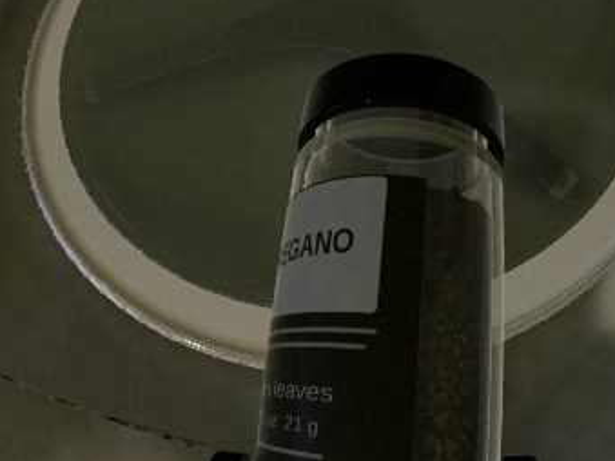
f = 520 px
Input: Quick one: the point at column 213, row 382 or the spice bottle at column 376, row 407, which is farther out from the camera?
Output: The point at column 213, row 382.
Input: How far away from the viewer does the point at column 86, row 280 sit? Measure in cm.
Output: 17.1 centimetres.
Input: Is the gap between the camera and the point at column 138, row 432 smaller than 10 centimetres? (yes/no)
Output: No.
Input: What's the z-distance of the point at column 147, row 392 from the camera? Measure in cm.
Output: 15.2 centimetres.
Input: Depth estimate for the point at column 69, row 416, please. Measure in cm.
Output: 20.3 centimetres.
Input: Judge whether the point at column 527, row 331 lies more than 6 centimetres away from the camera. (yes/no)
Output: Yes.
